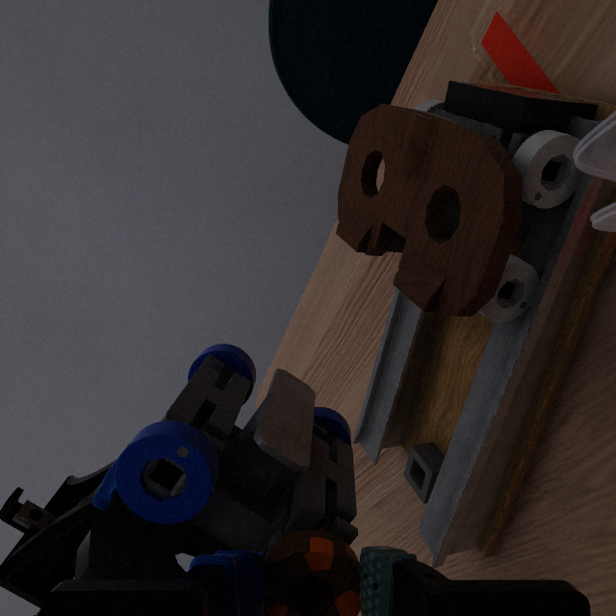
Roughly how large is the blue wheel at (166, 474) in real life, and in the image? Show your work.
True size ≈ 3.3 cm
Edges: (166, 420), (166, 523)
Size in the image = 523 − 420 = 103 px
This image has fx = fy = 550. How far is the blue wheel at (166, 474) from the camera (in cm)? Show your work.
Distance = focal length × true size / size in the image = 550 × 3.3 / 103 = 17.6 cm
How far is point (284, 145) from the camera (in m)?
1.204
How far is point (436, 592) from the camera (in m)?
0.101
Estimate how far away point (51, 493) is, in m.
1.237
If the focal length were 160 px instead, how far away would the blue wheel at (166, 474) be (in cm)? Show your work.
Distance = focal length × true size / size in the image = 160 × 3.3 / 103 = 5.1 cm
